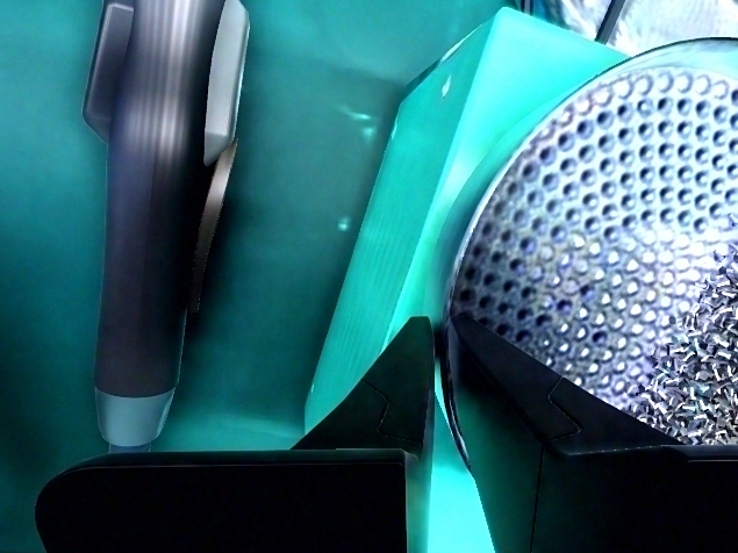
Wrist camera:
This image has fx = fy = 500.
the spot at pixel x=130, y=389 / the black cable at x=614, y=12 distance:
241 mm
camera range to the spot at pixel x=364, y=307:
165 mm
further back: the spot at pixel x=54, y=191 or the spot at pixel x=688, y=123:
the spot at pixel x=54, y=191
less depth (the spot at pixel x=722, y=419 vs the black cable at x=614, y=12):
the spot at pixel x=722, y=419
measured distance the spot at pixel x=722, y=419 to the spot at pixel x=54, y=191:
243 mm
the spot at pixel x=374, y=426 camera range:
63 mm
